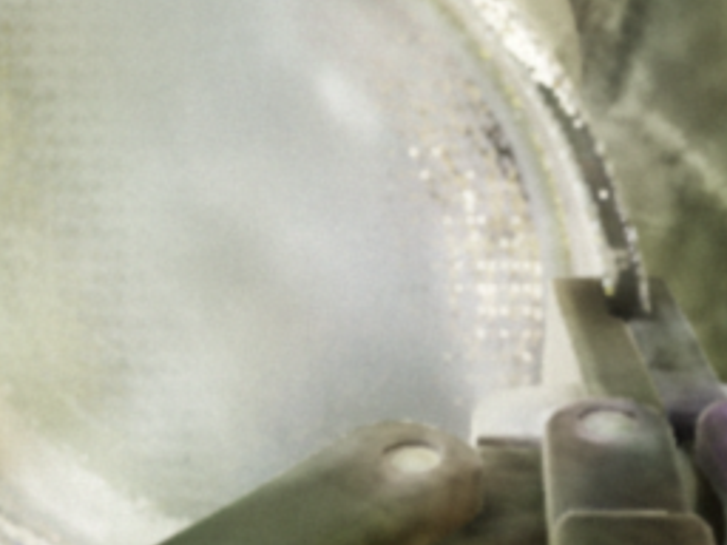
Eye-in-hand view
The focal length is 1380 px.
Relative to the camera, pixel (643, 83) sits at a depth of 0.29 metres.
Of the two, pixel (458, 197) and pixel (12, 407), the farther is pixel (12, 407).
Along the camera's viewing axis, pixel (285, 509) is 0.11 metres out.
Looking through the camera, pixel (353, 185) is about 0.19 metres away.
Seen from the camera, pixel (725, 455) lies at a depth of 0.12 metres.
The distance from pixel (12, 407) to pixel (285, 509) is 0.11 metres.
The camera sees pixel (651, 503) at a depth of 0.11 metres.
